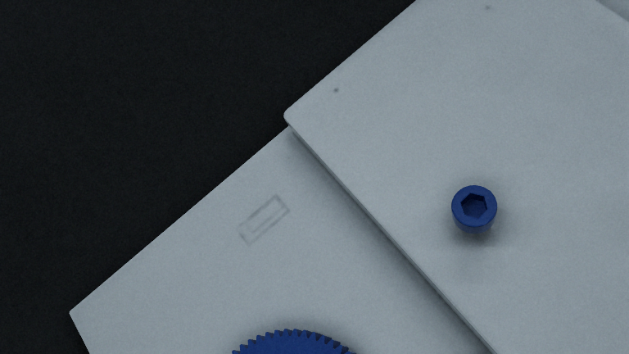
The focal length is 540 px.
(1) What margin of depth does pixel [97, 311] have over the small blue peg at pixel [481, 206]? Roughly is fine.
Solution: Roughly 0.05 metres.
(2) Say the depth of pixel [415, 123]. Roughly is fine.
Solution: Estimated at 0.18 metres.
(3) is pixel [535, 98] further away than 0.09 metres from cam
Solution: Yes.
